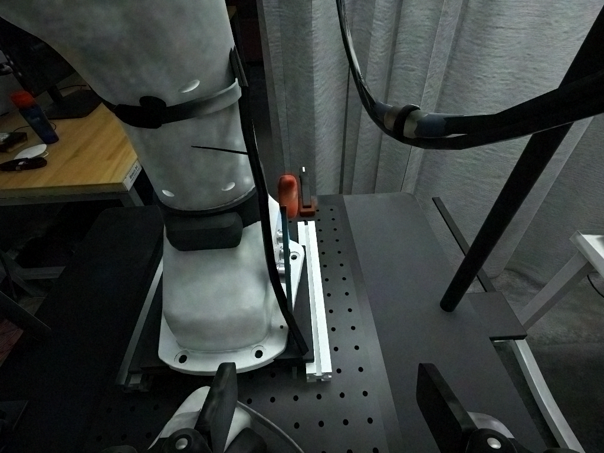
Operator: The blue bottle at column 40, row 130 or the spot at pixel column 276, row 387: which one is farther away from the camera?
Robot: blue bottle at column 40, row 130
Operator: How much distance lies between the blue bottle at column 40, row 130 and the spot at pixel column 276, row 387, point to point (centimetres)? Digits only.
Robot: 162.4
Operator: Is the spot at pixel column 573, row 104 or the spot at pixel column 541, row 24 the nearer one?
Robot: spot at pixel column 573, row 104
